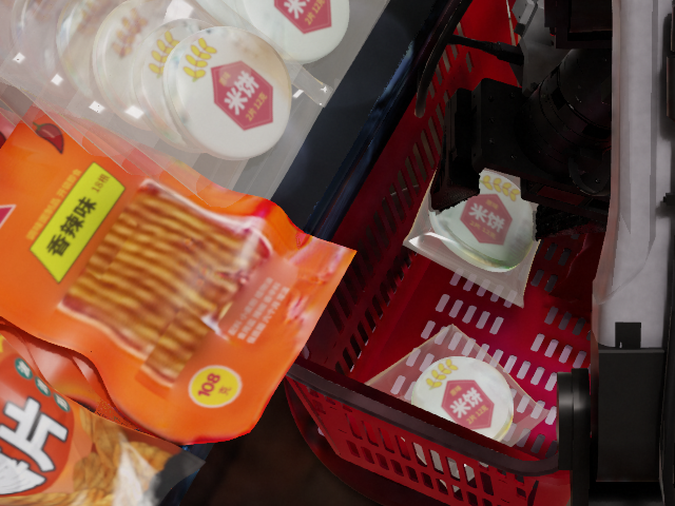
Relative to the camera, pixel (567, 28) sits at a depth of 0.90 meters.
The picture puts pixel (425, 428) at a depth of 0.97 meters.
The depth of pixel (602, 98) is 0.90 meters.
Looking through the camera, pixel (493, 318) is about 1.22 meters away.
